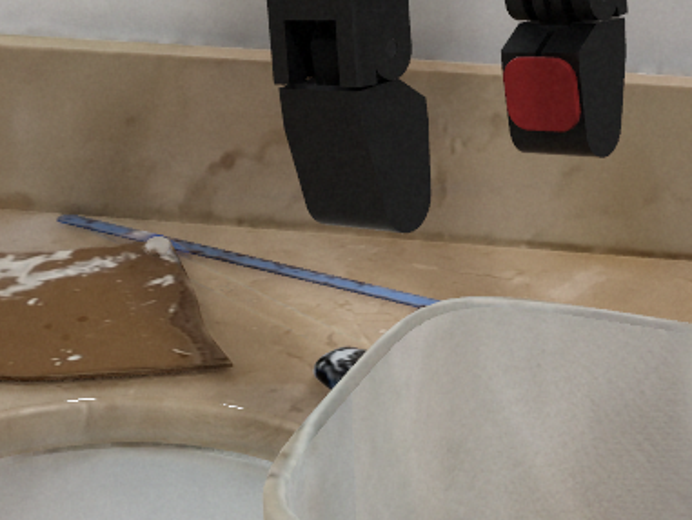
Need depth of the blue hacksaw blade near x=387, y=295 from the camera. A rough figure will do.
About 87 cm.

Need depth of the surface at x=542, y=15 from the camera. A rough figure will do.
About 67 cm.

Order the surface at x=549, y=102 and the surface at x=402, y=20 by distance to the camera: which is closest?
The surface at x=402, y=20.

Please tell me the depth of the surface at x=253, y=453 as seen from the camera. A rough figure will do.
About 75 cm.

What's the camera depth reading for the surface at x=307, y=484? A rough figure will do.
About 48 cm.

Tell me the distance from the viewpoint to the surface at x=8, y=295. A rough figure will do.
About 85 cm.

